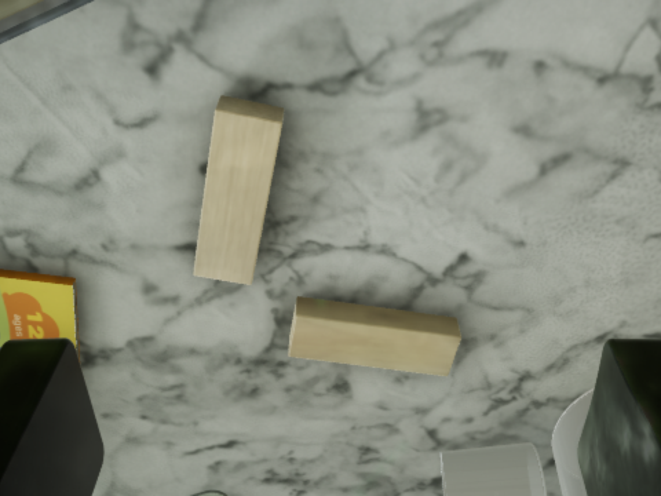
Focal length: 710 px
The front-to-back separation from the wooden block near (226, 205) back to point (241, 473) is 10.9 centimetres.
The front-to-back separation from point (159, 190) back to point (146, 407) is 6.7 centimetres.
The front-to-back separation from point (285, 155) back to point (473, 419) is 8.2 centimetres.
